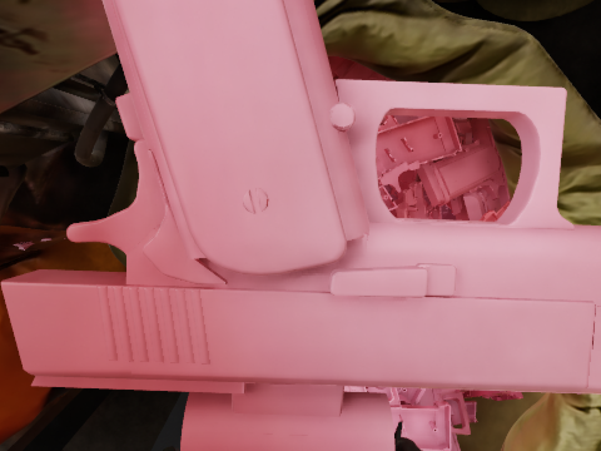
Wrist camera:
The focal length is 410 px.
Distance of point x=276, y=340 from the lens in centimeters? Just the number. 8.1
Work out which of point x=546, y=40 and point x=392, y=323 is closer to the camera. point x=392, y=323
Is point x=338, y=127 more than 5 cm from where the picture was taken? Yes
